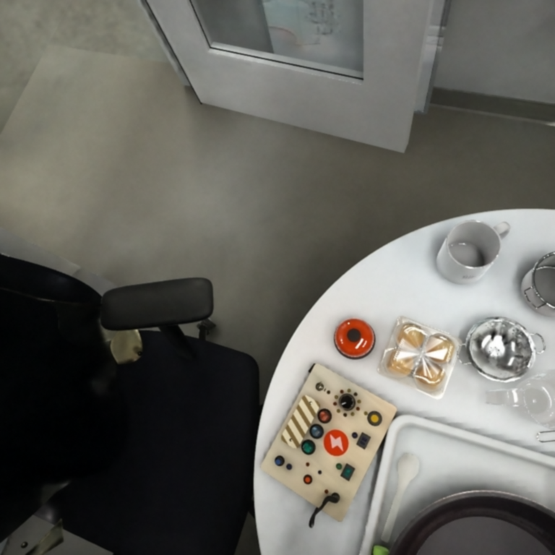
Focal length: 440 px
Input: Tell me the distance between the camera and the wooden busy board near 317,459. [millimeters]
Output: 697 millimetres
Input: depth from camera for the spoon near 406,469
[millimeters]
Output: 687 millimetres
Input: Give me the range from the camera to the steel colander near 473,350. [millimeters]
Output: 710 millimetres
